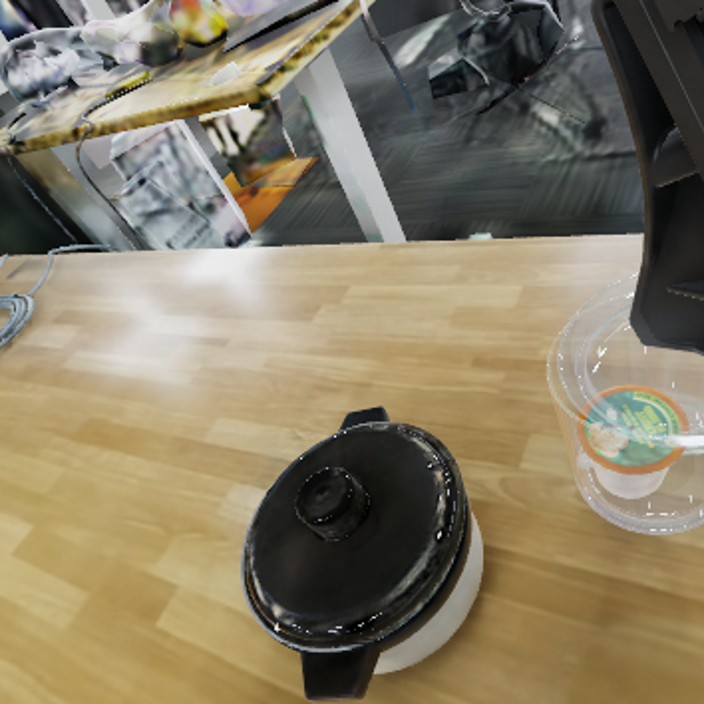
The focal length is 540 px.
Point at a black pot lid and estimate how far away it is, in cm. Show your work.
Location: (351, 547)
Opposite edges: (264, 625), (444, 445)
Apparent size = sqrt((444 - 264)^2 + (625 - 445)^2) = 255 px
True size ≈ 12.1 cm
Distance = focal length * true size / apparent size = 540 * 12.1 / 255 = 25.6 cm
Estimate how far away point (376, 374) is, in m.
0.44
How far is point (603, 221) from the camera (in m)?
1.67
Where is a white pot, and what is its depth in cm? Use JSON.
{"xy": [337, 675], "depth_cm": 23.8}
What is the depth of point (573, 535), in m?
0.30
